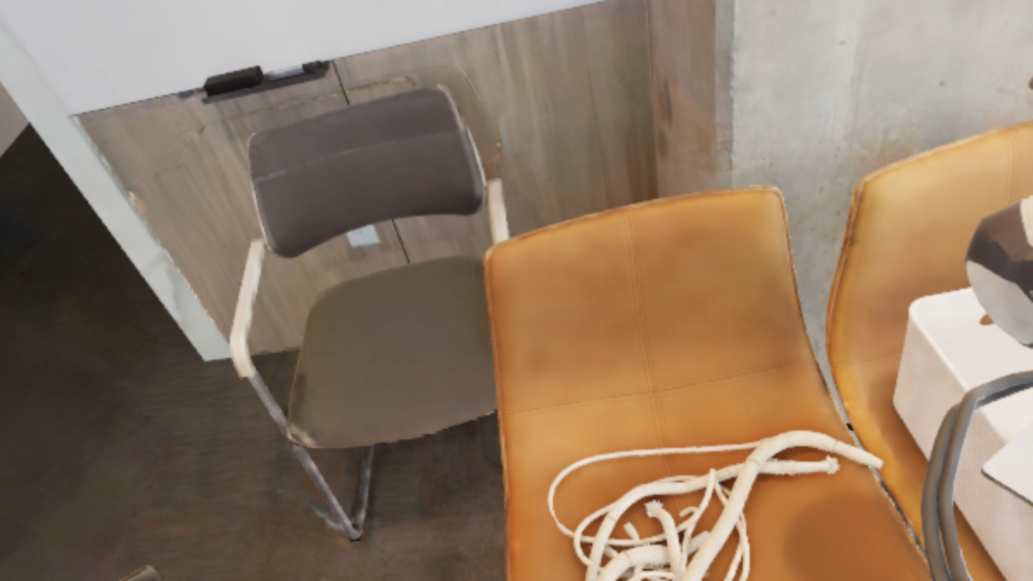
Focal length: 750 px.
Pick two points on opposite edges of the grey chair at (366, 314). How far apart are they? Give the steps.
Physical size ≈ 101.7 cm
Edge pixels: (351, 542), (382, 97)
Apparent size = √((382 - 351)² + (542 - 97)²) = 446 px
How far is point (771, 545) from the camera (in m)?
0.861
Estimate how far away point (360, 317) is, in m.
1.684
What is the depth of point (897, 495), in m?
0.846
